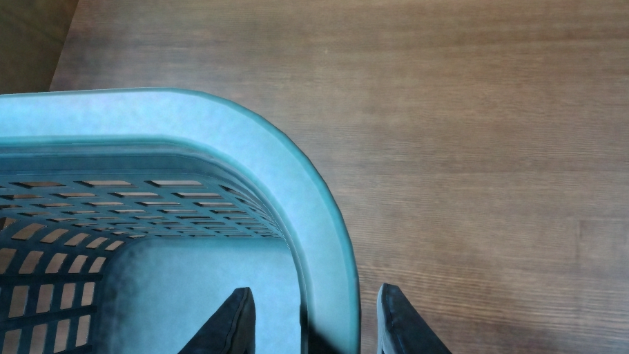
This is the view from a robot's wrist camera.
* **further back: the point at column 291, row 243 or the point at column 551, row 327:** the point at column 551, row 327
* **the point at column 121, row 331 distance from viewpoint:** 36.6 cm
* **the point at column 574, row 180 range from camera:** 35.9 cm
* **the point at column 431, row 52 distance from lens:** 40.5 cm
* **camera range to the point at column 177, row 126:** 11.8 cm
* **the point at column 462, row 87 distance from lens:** 39.2 cm
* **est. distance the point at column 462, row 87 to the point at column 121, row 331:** 43.0 cm
